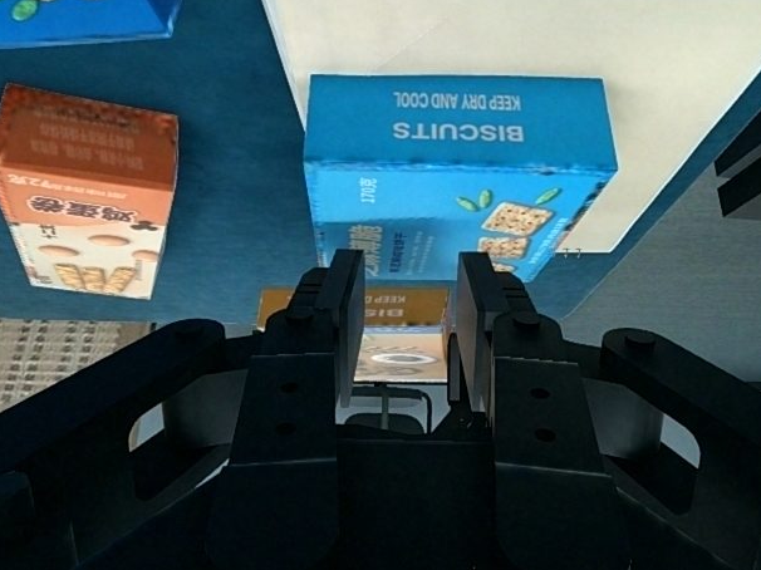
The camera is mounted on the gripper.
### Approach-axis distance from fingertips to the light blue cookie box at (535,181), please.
5.3 inches

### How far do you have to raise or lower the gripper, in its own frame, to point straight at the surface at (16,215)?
1.6 inches down

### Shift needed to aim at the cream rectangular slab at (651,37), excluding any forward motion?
3.9 inches to the right, 2.3 inches up

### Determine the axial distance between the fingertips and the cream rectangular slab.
5.3 inches

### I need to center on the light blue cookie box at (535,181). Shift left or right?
Right

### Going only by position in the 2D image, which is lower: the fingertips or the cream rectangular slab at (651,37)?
The fingertips

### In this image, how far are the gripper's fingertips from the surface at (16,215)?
11.7 inches

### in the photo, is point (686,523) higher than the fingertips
No

